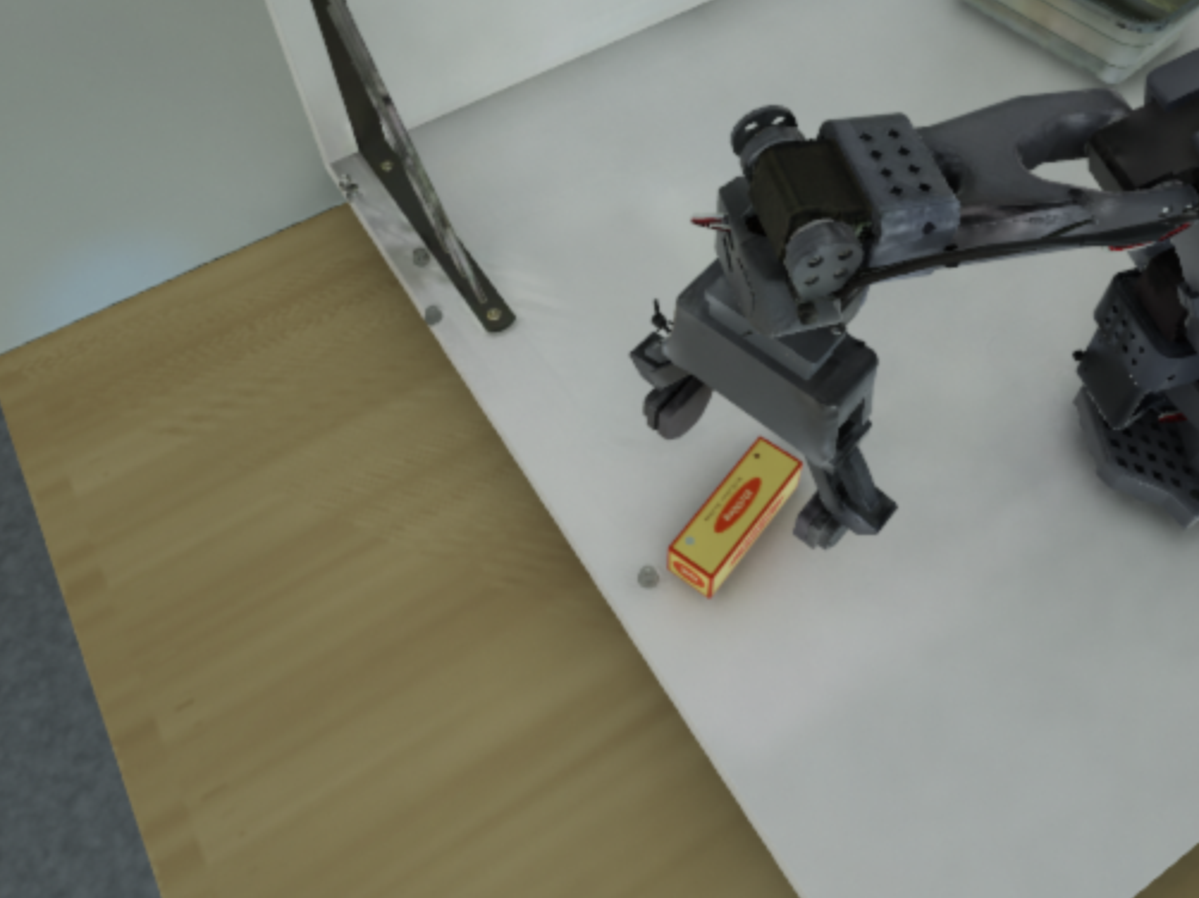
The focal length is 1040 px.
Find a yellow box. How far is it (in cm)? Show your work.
Location: (755, 497)
Endpoints: (683, 580), (784, 451)
Apparent size = √((784 − 683)² + (580 − 451)²) = 164 px
True size ≈ 8.4 cm
Depth = focal length × true size ÷ apparent size = 1040 × 8.4 ÷ 164 = 53.3 cm
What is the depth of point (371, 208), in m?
0.681
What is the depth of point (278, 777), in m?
0.497
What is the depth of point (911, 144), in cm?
34.3
